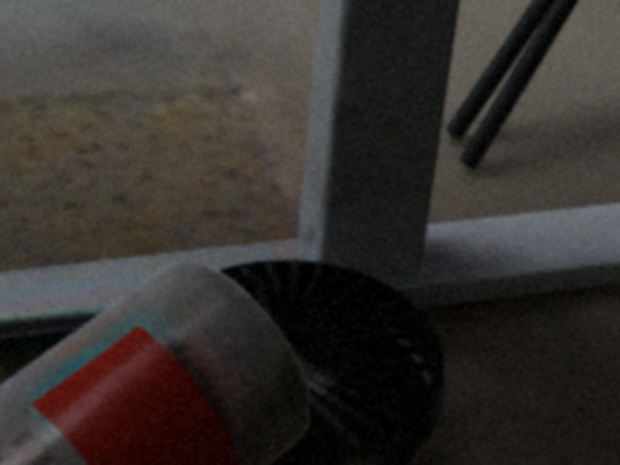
Q: From the viewpoint of this shot, is the point at (281, 141) under 11 ft away? Return a boolean.
A: true
Q: From the camera's point of view, which is nearer: the point at (373, 160) or the point at (122, 386)?
A: the point at (122, 386)
Q: Give the depth of the point at (145, 350) relative to the camera. I need it in feet.
A: 3.2 ft
Q: Let me know the depth of the point at (449, 112). I need it in feet.
A: 5.1 ft
Q: Where along the depth axis is the point at (413, 210), counting from the camera? I need it in feet.
A: 4.2 ft
Q: What is the distance between the camera and the point at (572, 34)? I need it in feet.
A: 5.5 ft
